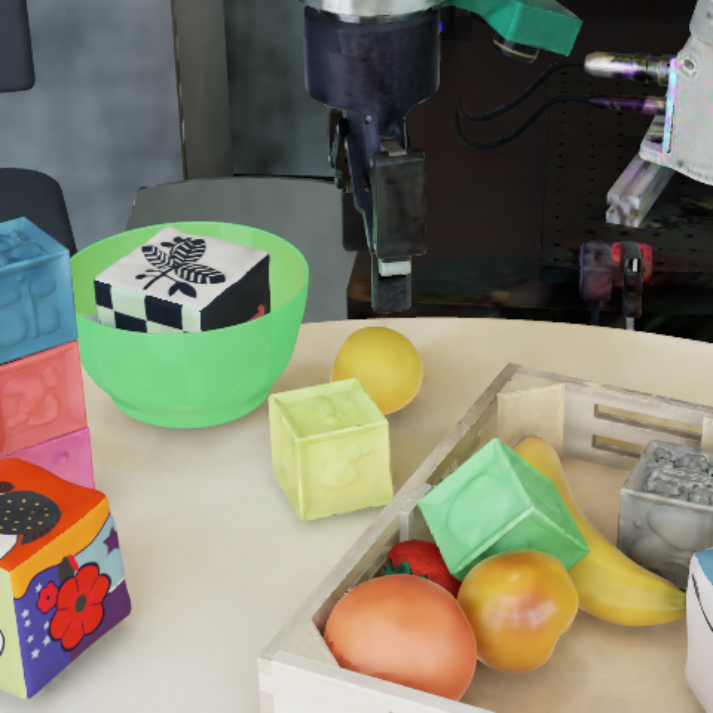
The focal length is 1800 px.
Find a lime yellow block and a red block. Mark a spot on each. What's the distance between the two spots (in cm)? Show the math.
Lime yellow block: at (342, 430), depth ≈ 97.9 cm
Red block: at (30, 410), depth ≈ 96.1 cm
Gap across the image ≈ 16.6 cm
Depth gap = 97.9 - 96.1 = 1.8 cm
Total distance = √(gap across the image² + depth gap²) = √(16.6² + 1.8²) = 16.7 cm
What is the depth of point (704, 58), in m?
1.384
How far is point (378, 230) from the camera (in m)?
0.969
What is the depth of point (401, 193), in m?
0.962
